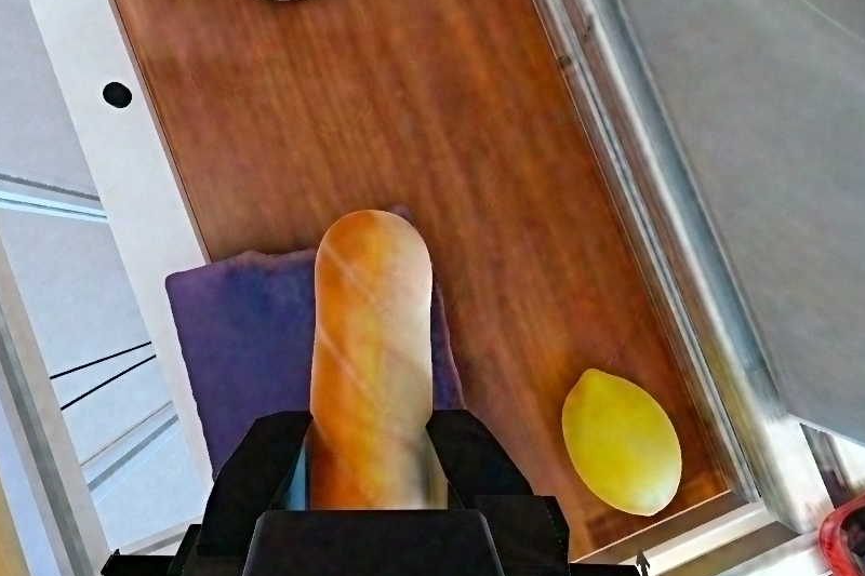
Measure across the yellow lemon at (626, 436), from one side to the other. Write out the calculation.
Real span ~ 4.1 cm
Edge pixels: (583, 480), (659, 404)
Span in pixels = sqrt((659 - 583)**2 + (480 - 404)**2) = 107 px
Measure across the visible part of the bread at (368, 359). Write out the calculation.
Real span ~ 3.1 cm
Edge pixels: (312, 359), (431, 360)
Span in pixels = sqrt((431 - 312)**2 + (360 - 359)**2) = 119 px
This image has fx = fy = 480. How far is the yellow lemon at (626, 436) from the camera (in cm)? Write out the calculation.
Depth = focal length * real span / span in pixels = 480 * 4.1 / 107 = 18.4 cm
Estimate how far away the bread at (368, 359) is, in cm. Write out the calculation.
Depth = focal length * real span / span in pixels = 480 * 3.1 / 119 = 12.5 cm
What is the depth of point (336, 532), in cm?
5.5
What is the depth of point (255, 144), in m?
0.210
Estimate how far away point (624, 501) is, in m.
0.176
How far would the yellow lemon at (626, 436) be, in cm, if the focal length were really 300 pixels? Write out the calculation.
Depth = focal length * real span / span in pixels = 300 * 4.1 / 107 = 11.5 cm
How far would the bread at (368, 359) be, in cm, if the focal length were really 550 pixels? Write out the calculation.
Depth = focal length * real span / span in pixels = 550 * 3.1 / 119 = 14.3 cm
